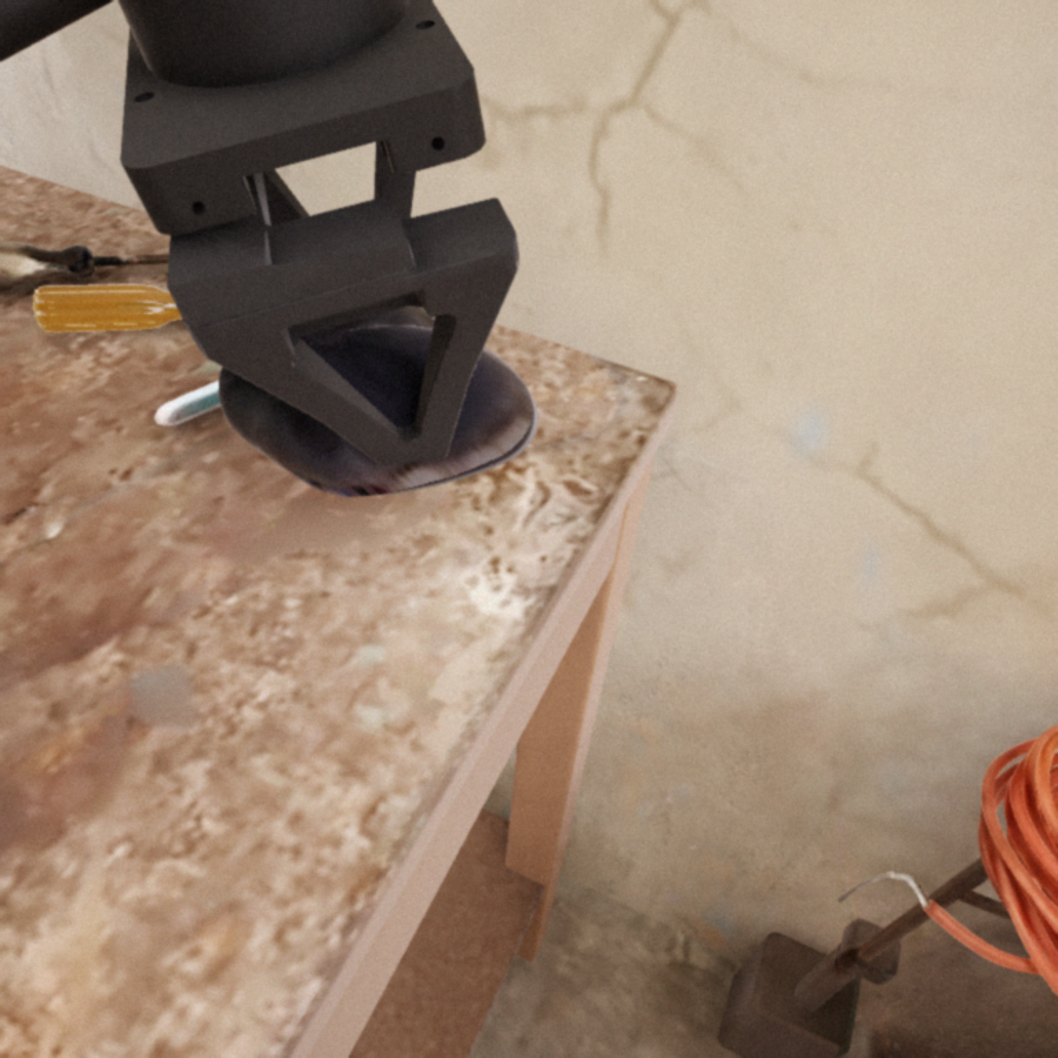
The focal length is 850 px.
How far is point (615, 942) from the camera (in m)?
0.823
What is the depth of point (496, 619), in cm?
25.6
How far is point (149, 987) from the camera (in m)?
0.184
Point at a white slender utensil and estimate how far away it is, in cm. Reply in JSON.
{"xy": [181, 405], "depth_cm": 30.1}
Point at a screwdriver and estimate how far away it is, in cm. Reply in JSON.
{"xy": [24, 261], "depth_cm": 34.8}
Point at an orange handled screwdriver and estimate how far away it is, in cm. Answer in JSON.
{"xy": [72, 314], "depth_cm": 32.5}
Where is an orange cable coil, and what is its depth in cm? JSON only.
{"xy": [1033, 832], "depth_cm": 33.0}
